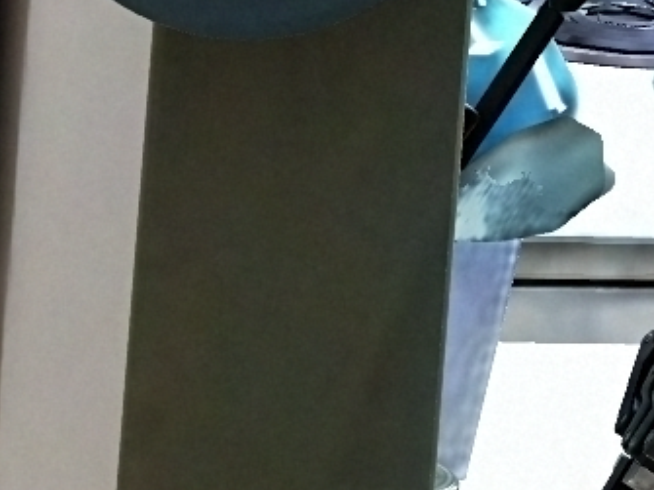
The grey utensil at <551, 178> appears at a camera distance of 2.7 metres.
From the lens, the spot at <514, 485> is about 3.0 metres away.
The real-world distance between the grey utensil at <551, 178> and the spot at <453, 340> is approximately 0.3 metres.
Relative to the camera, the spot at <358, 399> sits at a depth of 2.0 metres.
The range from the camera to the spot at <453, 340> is 3.0 metres.
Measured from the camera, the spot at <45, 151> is 2.2 metres away.
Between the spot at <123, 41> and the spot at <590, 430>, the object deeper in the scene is the spot at <590, 430>.
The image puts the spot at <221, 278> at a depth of 2.0 metres.
